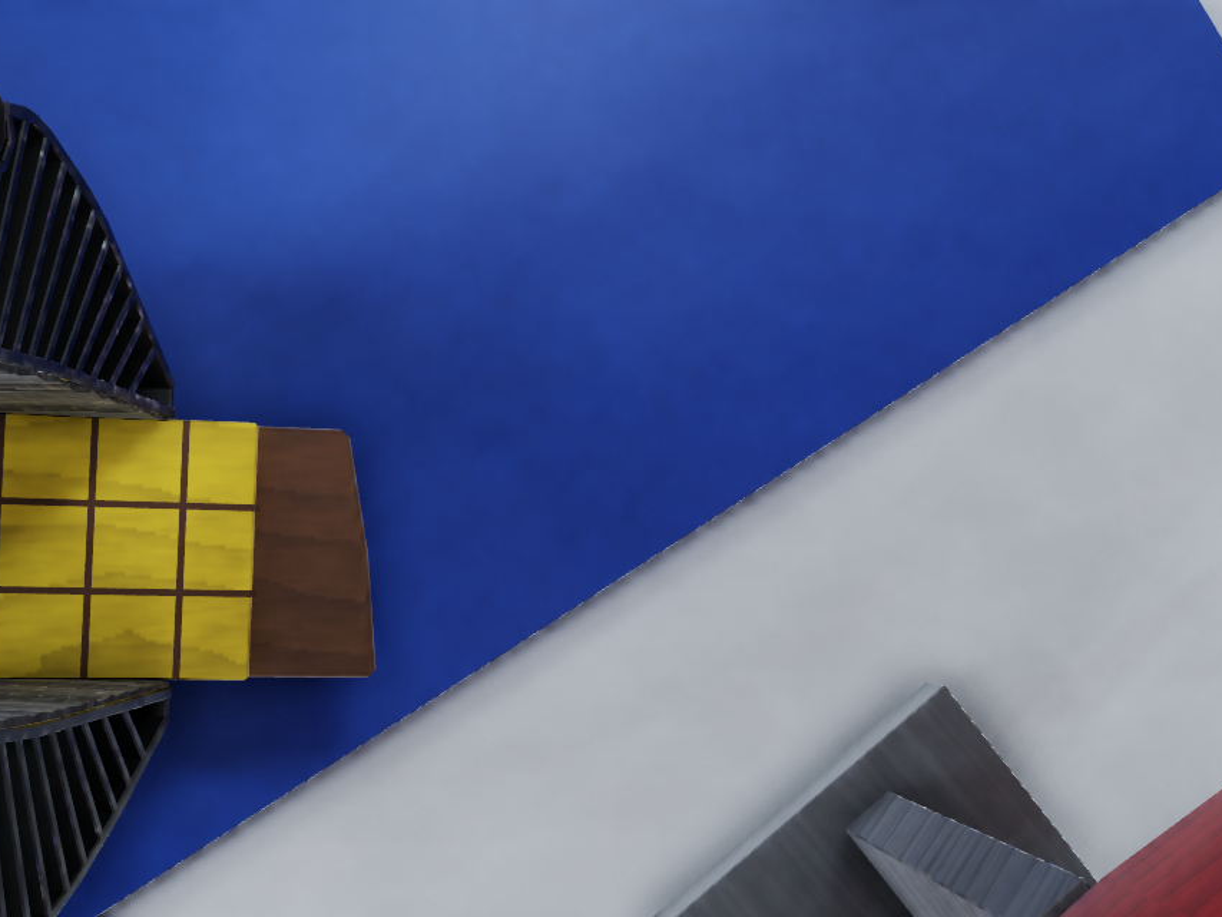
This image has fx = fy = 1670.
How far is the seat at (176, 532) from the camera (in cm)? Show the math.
Real span: about 3.0 cm
Edge pixels: (175, 679), (177, 420)
Span in pixels = sqrt((177 - 175)^2 + (679 - 420)^2) = 259 px
Depth = focal length * real span / span in pixels = 1670 * 3.0 / 259 = 19.3 cm
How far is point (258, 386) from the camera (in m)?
0.22
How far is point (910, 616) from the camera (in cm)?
23.7
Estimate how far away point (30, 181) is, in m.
0.16
